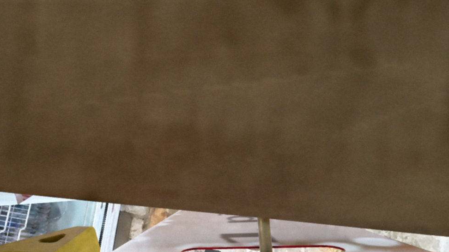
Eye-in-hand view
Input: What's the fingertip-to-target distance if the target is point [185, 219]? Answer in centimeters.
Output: 1.5 cm
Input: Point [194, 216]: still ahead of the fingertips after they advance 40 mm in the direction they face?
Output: no
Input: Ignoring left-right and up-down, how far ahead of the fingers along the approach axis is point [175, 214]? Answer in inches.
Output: 1.0 in
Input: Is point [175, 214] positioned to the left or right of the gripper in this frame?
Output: left
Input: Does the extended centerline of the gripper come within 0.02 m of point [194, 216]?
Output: yes
